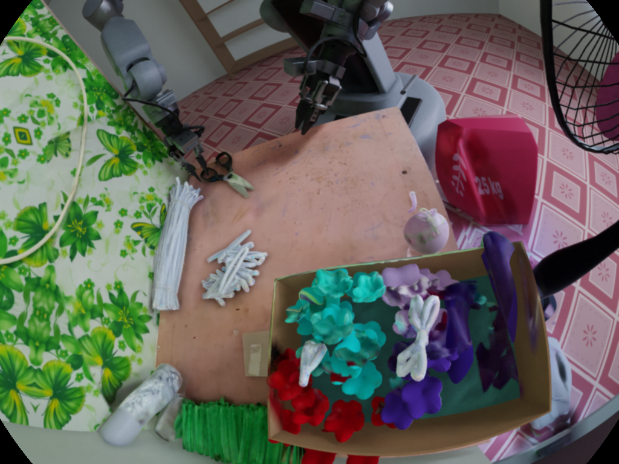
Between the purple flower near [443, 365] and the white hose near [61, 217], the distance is 53.7 centimeters.
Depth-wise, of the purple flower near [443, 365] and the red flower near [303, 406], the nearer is the purple flower.
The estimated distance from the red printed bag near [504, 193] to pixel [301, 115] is 62.4 centimeters.
